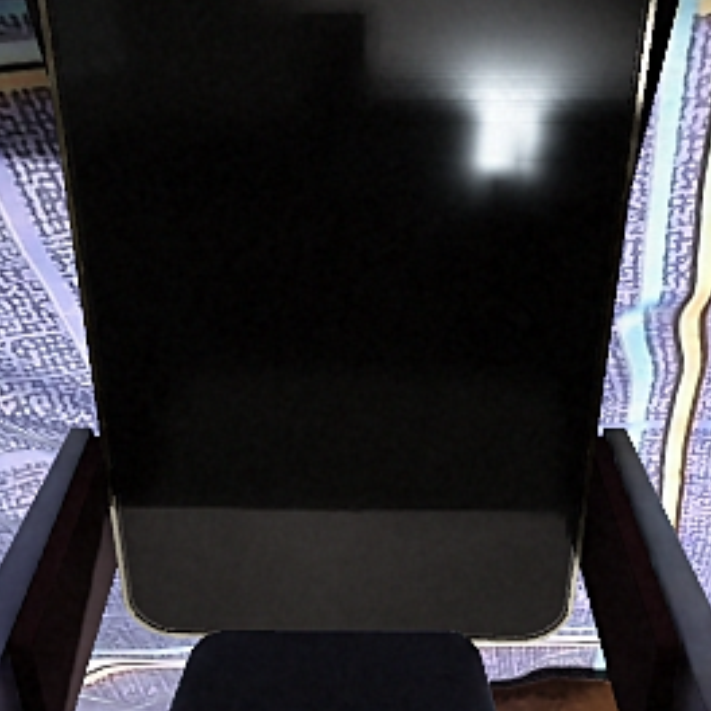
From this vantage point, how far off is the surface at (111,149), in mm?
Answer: The surface at (111,149) sits about 125 mm away.
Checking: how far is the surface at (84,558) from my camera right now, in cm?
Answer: Somewhere near 14.6 cm.
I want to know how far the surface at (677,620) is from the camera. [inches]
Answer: Approximately 4.9 in.
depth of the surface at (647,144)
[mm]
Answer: The surface at (647,144) sits about 215 mm away.
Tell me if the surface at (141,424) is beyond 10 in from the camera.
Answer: no
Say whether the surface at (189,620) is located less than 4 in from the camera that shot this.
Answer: no
